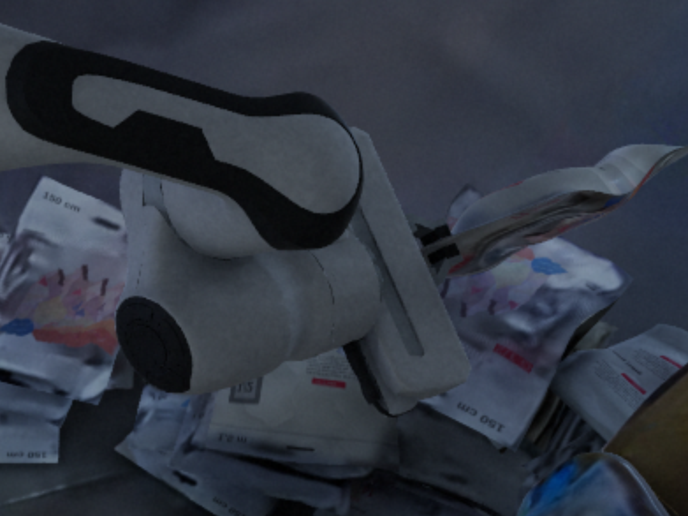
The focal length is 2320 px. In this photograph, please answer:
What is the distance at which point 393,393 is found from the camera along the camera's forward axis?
1.62 meters

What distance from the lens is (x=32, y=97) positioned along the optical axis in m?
1.36

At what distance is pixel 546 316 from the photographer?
2136 millimetres

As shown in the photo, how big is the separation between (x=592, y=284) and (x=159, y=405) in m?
0.43

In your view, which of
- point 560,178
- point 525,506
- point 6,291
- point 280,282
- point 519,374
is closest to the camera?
point 280,282

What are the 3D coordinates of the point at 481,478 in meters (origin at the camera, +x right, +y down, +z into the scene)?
(0.129, 0.207, 2.182)

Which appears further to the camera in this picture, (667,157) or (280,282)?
(667,157)

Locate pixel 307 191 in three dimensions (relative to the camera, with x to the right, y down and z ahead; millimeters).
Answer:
(-23, -42, 1450)

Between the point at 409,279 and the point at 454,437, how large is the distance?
55.8 centimetres

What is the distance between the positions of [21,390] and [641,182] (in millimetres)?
756

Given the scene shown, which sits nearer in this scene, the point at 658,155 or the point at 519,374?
the point at 658,155

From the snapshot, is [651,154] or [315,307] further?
[651,154]

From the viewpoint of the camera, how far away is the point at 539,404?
2.08 metres

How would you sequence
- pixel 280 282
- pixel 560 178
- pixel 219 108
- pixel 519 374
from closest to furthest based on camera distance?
pixel 219 108 → pixel 280 282 → pixel 560 178 → pixel 519 374

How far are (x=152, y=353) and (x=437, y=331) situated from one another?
23.6cm

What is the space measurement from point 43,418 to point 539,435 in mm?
483

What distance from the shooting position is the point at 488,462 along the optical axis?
218.1cm

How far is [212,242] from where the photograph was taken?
1.50 meters

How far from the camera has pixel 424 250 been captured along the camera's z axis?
1703mm

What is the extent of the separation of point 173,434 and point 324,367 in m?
0.16

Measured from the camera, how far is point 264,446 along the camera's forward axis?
7.103 feet

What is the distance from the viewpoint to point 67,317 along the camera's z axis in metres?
2.29

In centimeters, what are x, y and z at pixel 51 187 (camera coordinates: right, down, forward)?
(-30.7, -7.4, 242.8)
